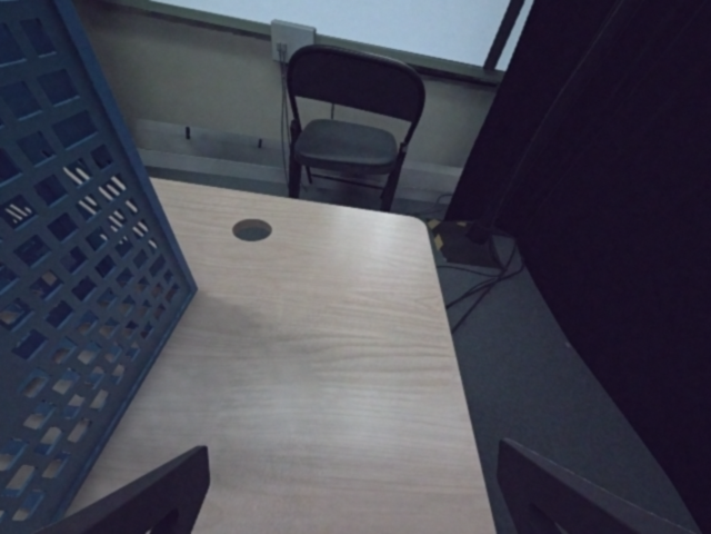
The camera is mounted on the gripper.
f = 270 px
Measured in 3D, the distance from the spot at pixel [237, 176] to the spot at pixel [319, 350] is 153.8 centimetres.
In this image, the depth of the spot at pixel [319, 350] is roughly 26.3 centimetres.
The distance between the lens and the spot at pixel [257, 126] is 141.0 centimetres.
